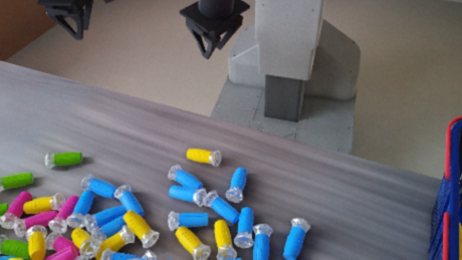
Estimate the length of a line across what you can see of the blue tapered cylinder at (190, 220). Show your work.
Physical span ≈ 5.5 cm
Edge pixels: (167, 220), (207, 220)
Span in pixels = 207 - 167 = 40 px
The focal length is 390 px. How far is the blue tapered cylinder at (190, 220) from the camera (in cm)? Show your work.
Depth = focal length × physical span / span in pixels = 390 × 5.5 / 40 = 53.6 cm
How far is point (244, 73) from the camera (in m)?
1.488
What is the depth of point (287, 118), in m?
1.375
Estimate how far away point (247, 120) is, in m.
1.383
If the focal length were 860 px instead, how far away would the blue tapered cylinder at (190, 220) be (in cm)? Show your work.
Depth = focal length × physical span / span in pixels = 860 × 5.5 / 40 = 118.2 cm
